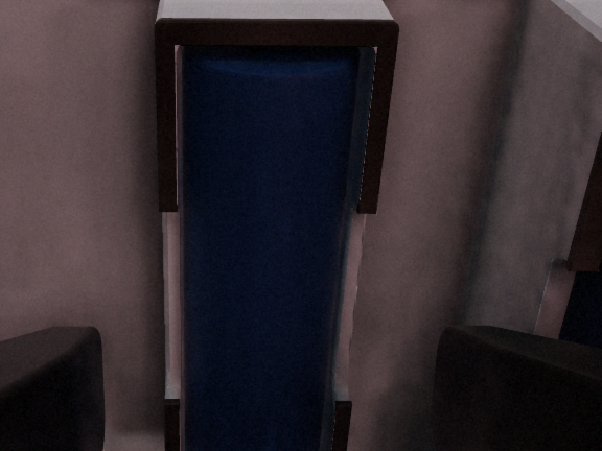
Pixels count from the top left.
Input: Where's point (111, 376) relative to you, gripper frame, all three ways?
Output: Left: 16 mm / down: 14 mm / forward: 22 mm
Input: how much do we translate the arm in the plane normal to the approach direction to target point (528, 108)
Options: right: 23 mm / up: 20 mm | left: 23 mm / up: 20 mm | left: 23 mm / down: 20 mm | right: 23 mm / down: 20 mm
Output: right: 23 mm / up: 20 mm
Input: Could you estimate how far point (439, 115) is from the fingertips of the gripper?
Options: 19 mm | 8 mm | 13 mm | 30 mm
Output: 30 mm
